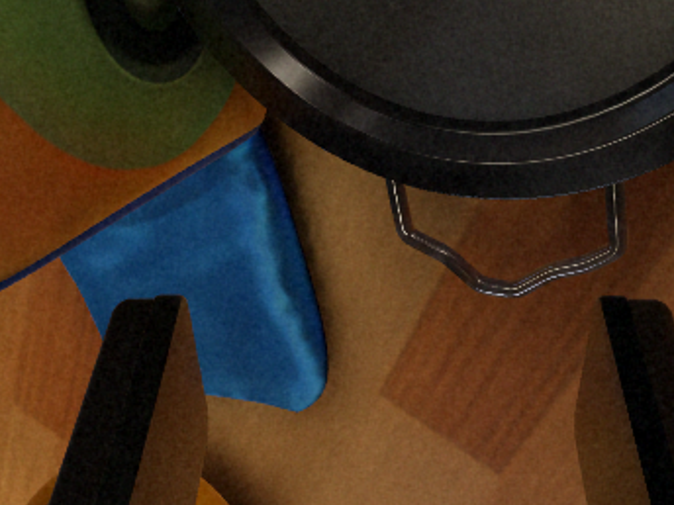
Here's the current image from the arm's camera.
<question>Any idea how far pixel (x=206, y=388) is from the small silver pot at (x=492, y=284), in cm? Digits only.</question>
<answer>9.9</answer>
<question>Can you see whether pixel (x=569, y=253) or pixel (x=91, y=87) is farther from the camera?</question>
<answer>pixel (x=569, y=253)</answer>
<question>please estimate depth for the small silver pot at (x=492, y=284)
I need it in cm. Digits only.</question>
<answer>14.1</answer>
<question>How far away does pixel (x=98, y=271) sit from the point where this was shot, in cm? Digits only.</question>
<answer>21.5</answer>
